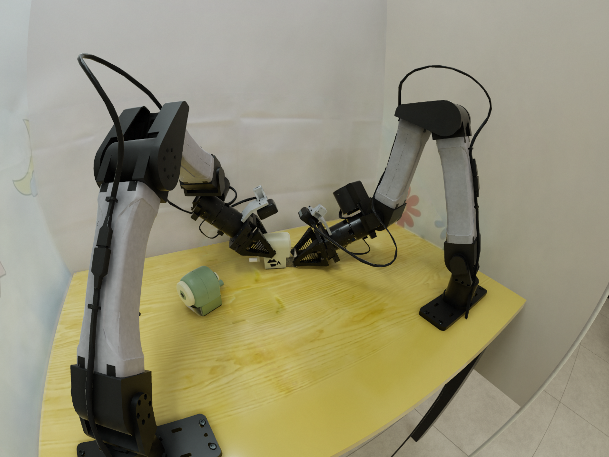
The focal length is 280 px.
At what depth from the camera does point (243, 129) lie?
668mm

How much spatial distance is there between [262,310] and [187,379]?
0.659ft

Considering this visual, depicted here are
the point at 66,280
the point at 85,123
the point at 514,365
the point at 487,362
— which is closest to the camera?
the point at 85,123

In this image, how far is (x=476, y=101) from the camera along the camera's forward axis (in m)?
0.568

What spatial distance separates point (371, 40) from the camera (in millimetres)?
740

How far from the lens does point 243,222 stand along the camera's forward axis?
58.7 cm

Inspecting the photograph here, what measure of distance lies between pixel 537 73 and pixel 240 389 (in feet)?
2.717

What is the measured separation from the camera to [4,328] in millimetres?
247

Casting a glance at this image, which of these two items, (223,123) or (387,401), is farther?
(223,123)

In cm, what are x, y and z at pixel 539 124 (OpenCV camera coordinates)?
(51.1, -22.5, 44.2)

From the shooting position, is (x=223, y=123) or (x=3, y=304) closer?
(x=3, y=304)

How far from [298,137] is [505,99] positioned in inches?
21.64

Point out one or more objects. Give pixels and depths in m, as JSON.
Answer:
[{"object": "white pencil sharpener", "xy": [278, 244], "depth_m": 0.630}, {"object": "green pencil sharpener", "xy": [203, 284], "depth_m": 0.480}]

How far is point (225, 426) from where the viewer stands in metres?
0.302

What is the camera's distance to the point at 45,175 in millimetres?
456

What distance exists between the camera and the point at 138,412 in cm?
19.7

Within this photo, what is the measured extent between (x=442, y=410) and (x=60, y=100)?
1356mm

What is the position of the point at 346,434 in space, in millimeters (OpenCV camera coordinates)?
(54, 267, 300)
